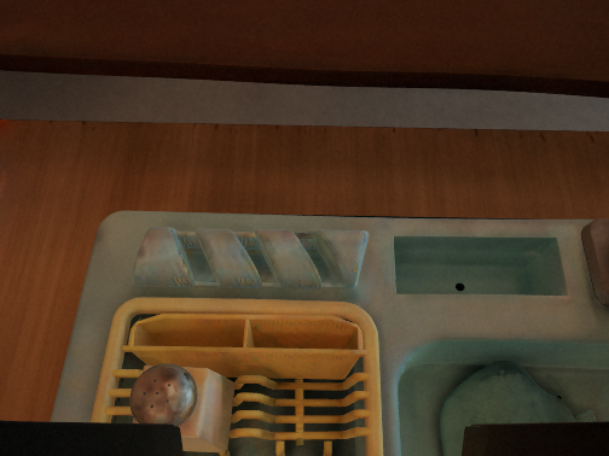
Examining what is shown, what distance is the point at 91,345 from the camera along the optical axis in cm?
24.7

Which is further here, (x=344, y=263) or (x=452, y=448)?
(x=452, y=448)

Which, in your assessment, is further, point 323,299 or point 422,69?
point 422,69

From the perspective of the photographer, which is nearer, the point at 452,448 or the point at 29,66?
the point at 452,448

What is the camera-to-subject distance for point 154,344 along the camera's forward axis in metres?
0.26

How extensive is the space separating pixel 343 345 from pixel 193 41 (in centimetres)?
21.0

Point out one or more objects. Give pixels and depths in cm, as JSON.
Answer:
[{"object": "yellow dish rack", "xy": [267, 335], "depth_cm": 26.1}]

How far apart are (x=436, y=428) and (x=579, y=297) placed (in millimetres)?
109

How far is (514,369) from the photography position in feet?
0.92

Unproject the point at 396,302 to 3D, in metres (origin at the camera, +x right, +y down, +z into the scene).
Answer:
(0.048, 0.039, 0.254)

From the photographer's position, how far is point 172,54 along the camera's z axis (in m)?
0.31

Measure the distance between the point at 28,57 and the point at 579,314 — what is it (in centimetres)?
35.3

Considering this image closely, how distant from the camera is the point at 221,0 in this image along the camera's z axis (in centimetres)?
33.2

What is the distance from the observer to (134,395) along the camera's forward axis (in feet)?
0.64

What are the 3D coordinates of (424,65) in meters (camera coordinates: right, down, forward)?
(0.076, -0.103, 0.308)

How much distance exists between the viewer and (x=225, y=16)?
0.33m

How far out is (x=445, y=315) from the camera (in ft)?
0.82

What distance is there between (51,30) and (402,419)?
0.32 m
